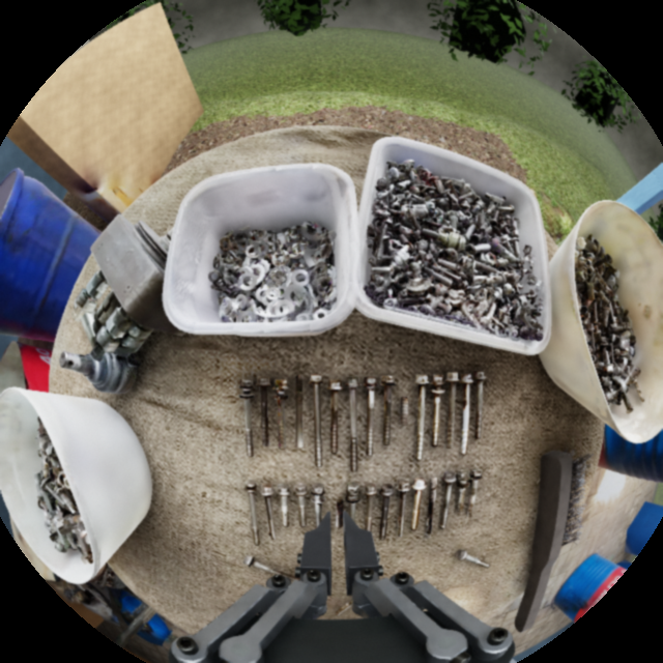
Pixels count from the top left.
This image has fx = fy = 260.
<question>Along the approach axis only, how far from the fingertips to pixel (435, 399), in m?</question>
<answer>Pixel (435, 399) is 0.025 m ahead.</answer>
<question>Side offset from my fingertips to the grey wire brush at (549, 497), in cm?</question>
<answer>Roughly 18.2 cm right.</answer>
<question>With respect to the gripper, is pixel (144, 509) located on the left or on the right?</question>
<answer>Pixel (144, 509)? left.</answer>
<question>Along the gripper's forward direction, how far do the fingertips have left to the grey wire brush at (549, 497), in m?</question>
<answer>Roughly 0.005 m ahead of the tips.</answer>
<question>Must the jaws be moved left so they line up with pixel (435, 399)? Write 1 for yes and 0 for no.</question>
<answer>0</answer>
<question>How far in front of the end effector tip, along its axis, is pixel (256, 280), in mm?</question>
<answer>About 13 mm, forward only.</answer>
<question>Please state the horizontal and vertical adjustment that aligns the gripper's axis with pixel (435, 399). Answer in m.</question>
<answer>It's 0.069 m right and 0.069 m up.</answer>
